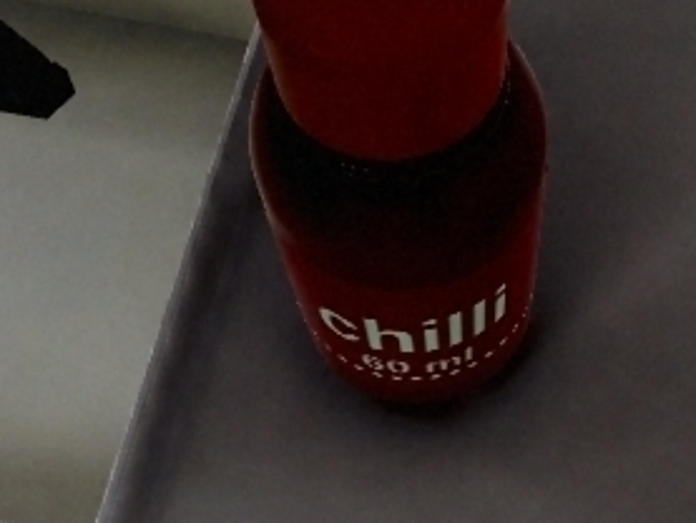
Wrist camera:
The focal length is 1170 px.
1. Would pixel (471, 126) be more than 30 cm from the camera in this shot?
No
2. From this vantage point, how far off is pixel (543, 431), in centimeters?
From where the picture was taken, pixel (543, 431) is about 22.0 cm away.
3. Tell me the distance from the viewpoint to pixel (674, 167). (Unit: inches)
Pixel (674, 167) lies at roughly 9.5 in from the camera.
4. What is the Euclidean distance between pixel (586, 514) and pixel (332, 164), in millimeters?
Pixel (332, 164) lies at a distance from pixel (586, 514) of about 94 mm.
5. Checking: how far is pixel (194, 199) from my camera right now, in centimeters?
Looking through the camera, pixel (194, 199) is about 32.8 cm away.
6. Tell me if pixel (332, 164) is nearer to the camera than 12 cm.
No
